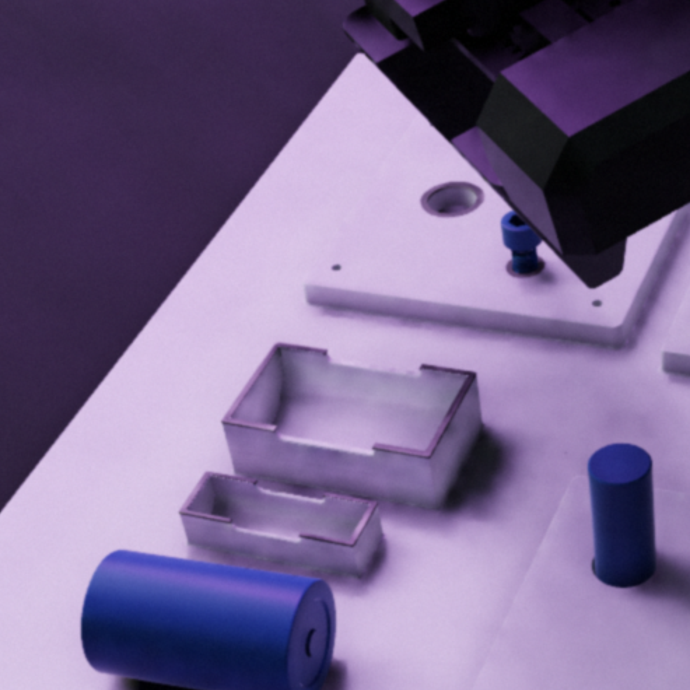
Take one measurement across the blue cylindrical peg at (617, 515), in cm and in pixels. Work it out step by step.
Real size ≈ 1.6 cm
Endpoints: (592, 517), (654, 513)
Size in pixels = √((654 − 592)² + (517 − 513)²) = 62 px
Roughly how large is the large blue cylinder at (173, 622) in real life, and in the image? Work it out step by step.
Real size ≈ 6.5 cm
Endpoints: (82, 609), (334, 646)
Size in pixels = √((334 − 82)² + (646 − 609)²) = 255 px
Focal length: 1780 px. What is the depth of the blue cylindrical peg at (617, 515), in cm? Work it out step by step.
Depth = focal length × real size ÷ size in pixels = 1780 × 1.6 ÷ 62 = 45.9 cm
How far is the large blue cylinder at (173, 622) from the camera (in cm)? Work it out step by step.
Depth = focal length × real size ÷ size in pixels = 1780 × 6.5 ÷ 255 = 45.4 cm
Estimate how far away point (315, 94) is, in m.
0.704
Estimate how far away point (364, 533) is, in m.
0.491
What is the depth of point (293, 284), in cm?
59.9
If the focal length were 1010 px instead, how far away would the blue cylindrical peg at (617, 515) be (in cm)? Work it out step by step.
Depth = focal length × real size ÷ size in pixels = 1010 × 1.6 ÷ 62 = 26.1 cm
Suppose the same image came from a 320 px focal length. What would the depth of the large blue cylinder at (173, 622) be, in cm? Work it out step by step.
Depth = focal length × real size ÷ size in pixels = 320 × 6.5 ÷ 255 = 8.2 cm
